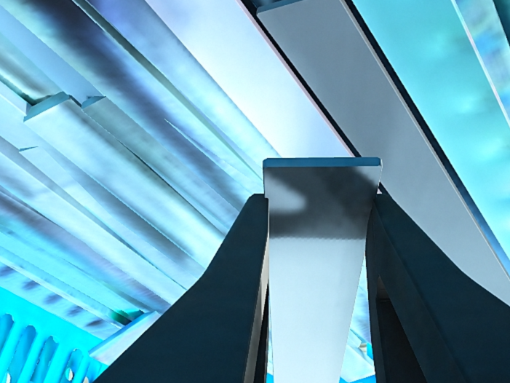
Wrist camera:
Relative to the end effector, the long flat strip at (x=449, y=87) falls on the right.
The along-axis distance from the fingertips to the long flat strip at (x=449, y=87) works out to 35 millimeters.
